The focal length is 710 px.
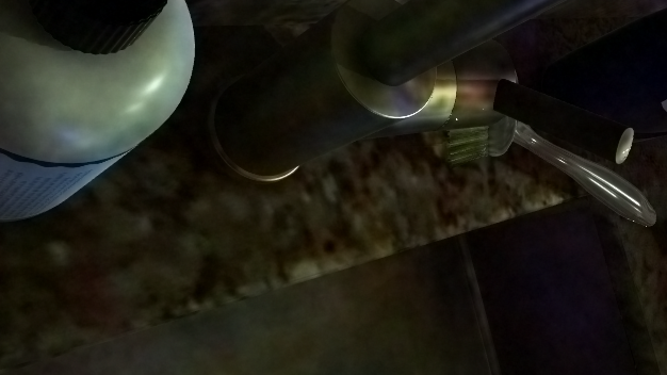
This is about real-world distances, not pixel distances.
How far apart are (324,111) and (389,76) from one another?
28 mm

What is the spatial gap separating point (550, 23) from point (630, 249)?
168 mm

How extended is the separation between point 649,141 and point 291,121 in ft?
1.179

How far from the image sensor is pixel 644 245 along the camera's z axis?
491 millimetres

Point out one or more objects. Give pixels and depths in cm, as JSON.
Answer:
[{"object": "tap", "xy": [245, 116], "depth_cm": 29.5}]

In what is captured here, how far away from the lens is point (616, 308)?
0.492m

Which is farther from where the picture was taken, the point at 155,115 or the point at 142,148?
the point at 142,148

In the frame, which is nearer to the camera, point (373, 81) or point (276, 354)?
point (373, 81)

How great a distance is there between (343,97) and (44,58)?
10.3 cm

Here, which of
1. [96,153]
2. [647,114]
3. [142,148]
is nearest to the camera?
[96,153]

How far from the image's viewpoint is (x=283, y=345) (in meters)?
0.502

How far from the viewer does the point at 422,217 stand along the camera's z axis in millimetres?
384

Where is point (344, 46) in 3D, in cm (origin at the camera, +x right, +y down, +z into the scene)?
(0.4, -4.9, 24.2)

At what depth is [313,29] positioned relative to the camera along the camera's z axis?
256mm

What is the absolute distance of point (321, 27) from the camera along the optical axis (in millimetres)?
249

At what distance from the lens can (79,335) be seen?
0.918ft

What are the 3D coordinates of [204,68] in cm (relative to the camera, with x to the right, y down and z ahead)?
(-5.9, -5.5, 33.1)

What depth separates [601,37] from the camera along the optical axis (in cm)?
42.1
